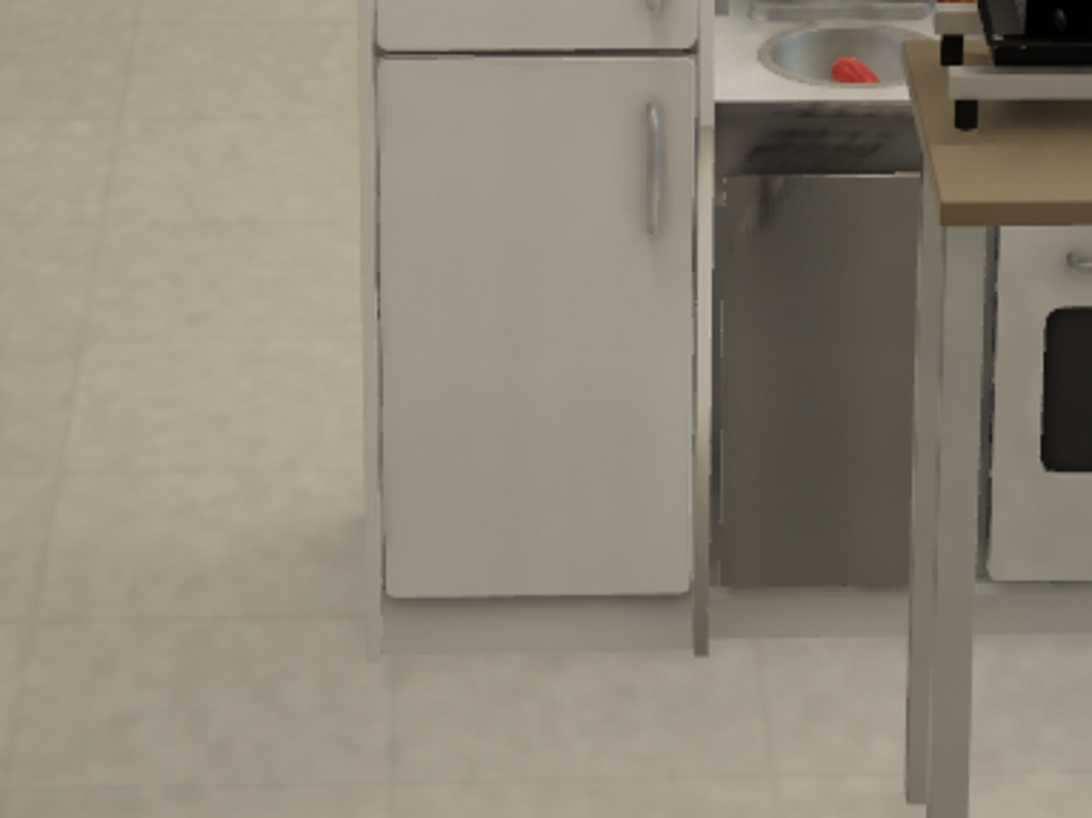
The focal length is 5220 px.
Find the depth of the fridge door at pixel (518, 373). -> ~14.3 feet
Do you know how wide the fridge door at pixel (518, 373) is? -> ~0.8 feet
